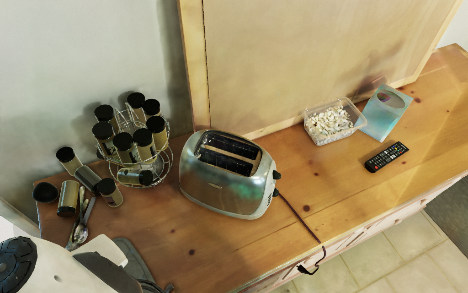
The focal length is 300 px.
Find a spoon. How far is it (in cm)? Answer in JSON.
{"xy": [79, 231], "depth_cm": 78.3}
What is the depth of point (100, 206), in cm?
83.3
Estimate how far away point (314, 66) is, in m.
0.859
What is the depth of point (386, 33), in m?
0.899
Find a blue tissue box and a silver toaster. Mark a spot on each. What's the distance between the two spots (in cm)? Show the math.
Blue tissue box: at (385, 108), depth ≈ 93.2 cm
Silver toaster: at (220, 179), depth ≈ 71.0 cm
Difference in the image plane ≈ 53.9 cm
Depth difference = 93.2 − 71.0 = 22.2 cm
Distance = √(difference in the image plane² + depth difference²) = √(53.9² + 22.2²) = 58.3 cm
